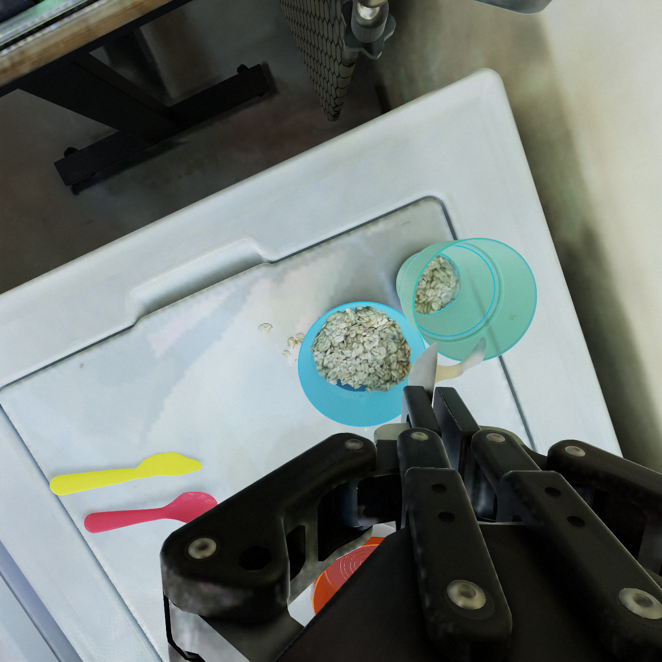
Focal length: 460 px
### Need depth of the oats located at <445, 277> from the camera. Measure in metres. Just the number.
0.434

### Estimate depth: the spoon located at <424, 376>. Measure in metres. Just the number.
0.169

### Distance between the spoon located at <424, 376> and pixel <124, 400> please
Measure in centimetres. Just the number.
40.3

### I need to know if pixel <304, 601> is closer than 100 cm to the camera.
Yes.

